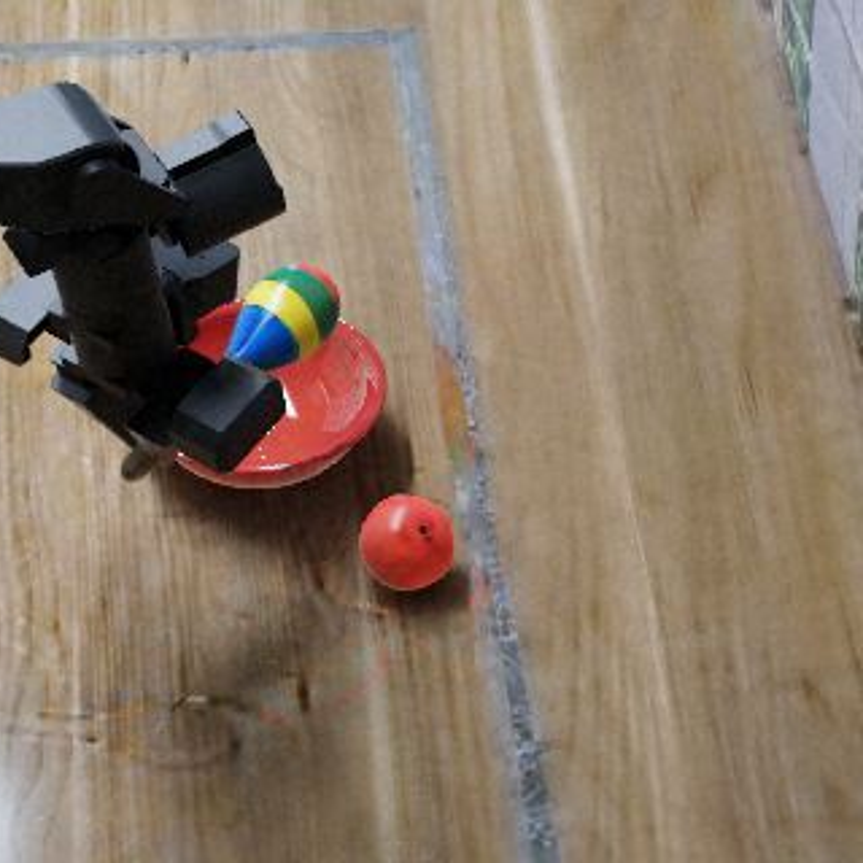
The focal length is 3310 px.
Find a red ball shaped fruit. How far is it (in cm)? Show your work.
Location: (387, 543)
Endpoints: (405, 496), (405, 590)
Apparent size = 590 - 496 = 94 px
Real size ≈ 5.7 cm
Depth = focal length · real size / apparent size = 3310 · 5.7 / 94 = 200.7 cm
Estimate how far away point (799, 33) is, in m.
2.32
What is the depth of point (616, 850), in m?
1.88
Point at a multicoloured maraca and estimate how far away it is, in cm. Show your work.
Location: (271, 335)
Endpoints: (245, 301), (331, 335)
Apparent size = √((331 - 245)² + (335 - 301)²) = 92 px
Real size ≈ 5.6 cm
Depth = focal length · real size / apparent size = 3310 · 5.6 / 92 = 201.5 cm
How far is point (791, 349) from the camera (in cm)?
218.7
